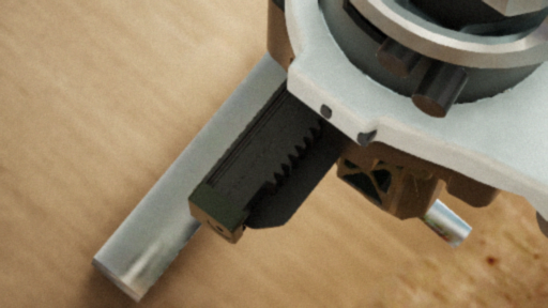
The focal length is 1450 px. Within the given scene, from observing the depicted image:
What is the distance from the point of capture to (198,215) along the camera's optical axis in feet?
0.998

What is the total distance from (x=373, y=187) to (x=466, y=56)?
0.364 feet

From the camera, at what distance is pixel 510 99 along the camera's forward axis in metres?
0.275

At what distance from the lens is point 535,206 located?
0.901 ft

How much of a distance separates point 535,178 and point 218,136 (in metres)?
0.154

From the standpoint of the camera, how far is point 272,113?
0.306m

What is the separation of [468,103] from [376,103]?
1.8 centimetres

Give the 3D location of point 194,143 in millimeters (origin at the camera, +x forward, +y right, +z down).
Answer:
(405, -22, -3)

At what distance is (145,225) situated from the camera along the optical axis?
0.398 meters

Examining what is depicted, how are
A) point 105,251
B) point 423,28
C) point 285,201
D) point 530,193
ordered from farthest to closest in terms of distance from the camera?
point 105,251, point 285,201, point 530,193, point 423,28

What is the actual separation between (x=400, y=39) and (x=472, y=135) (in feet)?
0.117

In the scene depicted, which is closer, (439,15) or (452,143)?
(439,15)

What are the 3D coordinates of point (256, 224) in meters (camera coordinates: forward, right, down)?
(0.307, -0.004, 0.015)

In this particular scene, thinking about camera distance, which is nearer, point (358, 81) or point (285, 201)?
point (358, 81)

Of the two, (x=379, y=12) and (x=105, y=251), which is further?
(x=105, y=251)

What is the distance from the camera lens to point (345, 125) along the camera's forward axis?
0.916ft

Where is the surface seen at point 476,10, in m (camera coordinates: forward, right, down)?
(0.248, 0.035, -0.025)

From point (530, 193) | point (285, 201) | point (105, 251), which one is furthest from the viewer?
point (105, 251)

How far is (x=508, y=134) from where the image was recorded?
0.272 meters

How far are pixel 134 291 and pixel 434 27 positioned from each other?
6.96 inches

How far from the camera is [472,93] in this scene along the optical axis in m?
0.272

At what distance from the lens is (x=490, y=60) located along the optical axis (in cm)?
24.2

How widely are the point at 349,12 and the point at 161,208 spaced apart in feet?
0.488
